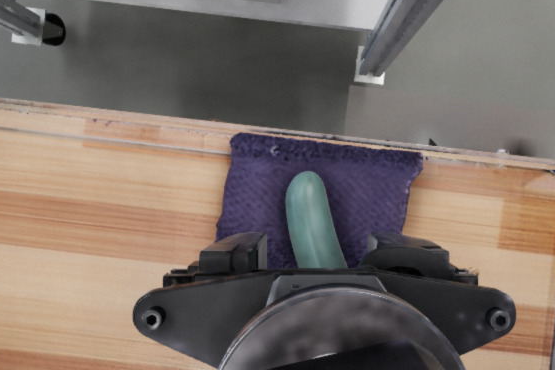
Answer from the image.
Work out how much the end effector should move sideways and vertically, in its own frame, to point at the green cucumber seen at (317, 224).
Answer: right 1 millimeter and up 12 millimeters
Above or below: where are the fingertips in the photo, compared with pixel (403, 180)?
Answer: below
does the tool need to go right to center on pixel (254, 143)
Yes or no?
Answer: no
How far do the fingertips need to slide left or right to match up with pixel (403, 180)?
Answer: right 48 millimeters
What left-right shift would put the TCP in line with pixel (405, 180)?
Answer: right 49 millimeters
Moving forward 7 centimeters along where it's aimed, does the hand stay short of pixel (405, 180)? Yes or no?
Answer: no
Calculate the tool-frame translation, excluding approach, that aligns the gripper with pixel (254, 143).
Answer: left 33 millimeters, up 53 millimeters
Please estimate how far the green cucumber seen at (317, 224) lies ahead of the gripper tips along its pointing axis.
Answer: 15 millimeters
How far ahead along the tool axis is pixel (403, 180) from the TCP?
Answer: 36 millimeters
